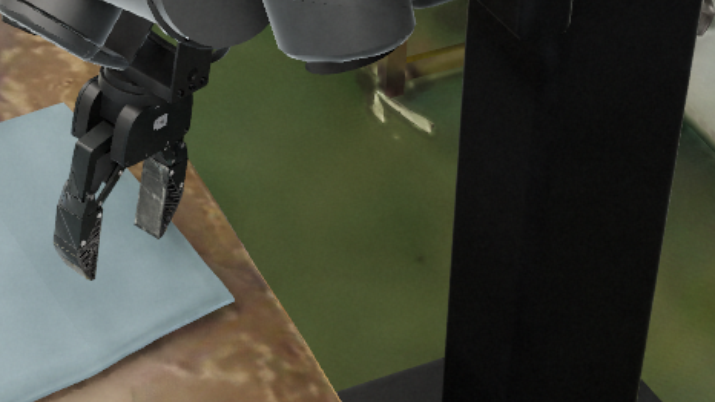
(1) What is the range offset of the surface at x=669, y=112 behind the surface at x=23, y=339?
Solution: 23 cm.
(2) What is the range offset of the surface at x=674, y=247 behind the surface at x=571, y=276?
Solution: 112 cm.
(3) What is the range offset of the surface at x=525, y=212 behind the surface at x=112, y=77?
Solution: 39 cm.
(4) What's the depth of the surface at x=657, y=382 in this frame?
Solution: 255 cm.
(5) how far the surface at x=674, y=247 from the surface at x=23, y=339
Solution: 162 cm.
(6) Using depth, how far is the surface at x=112, y=77 from the surface at x=571, y=276?
Solution: 61 cm.
(7) Can you estimate how far the surface at x=657, y=382 is from the surface at x=669, y=112?
Solution: 101 cm.
